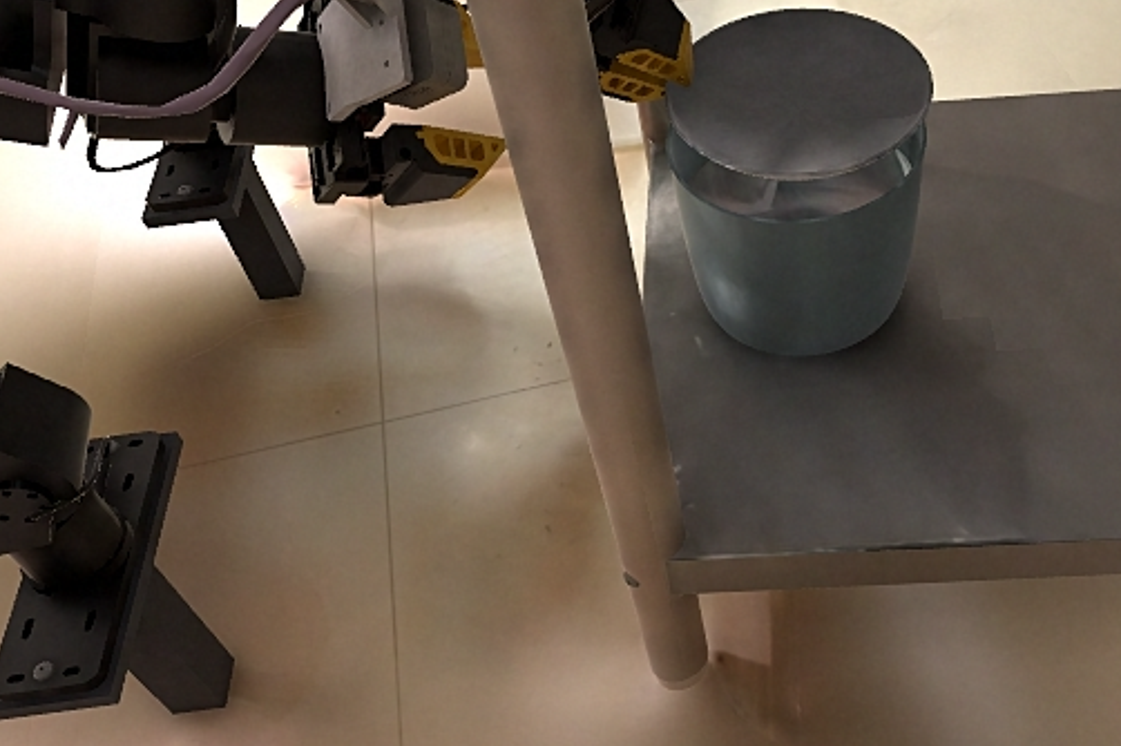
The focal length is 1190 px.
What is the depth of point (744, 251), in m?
0.791
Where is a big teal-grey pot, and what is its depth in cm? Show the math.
Location: (825, 275)
Edges: (685, 239), (912, 237)
Apparent size = √((912 - 685)² + (239 - 237)²) = 227 px
True size ≈ 15.8 cm
Distance = focal length · true size / apparent size = 1190 · 15.8 / 227 = 82.8 cm
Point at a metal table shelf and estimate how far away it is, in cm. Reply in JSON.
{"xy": [1066, 257], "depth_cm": 92.0}
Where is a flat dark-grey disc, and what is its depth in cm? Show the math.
Location: (800, 117)
Edges: (666, 94), (933, 94)
Apparent size = 933 - 666 = 267 px
True size ≈ 17.7 cm
Distance = focal length · true size / apparent size = 1190 · 17.7 / 267 = 78.9 cm
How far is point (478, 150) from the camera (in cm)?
63.9
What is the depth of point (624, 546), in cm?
75.7
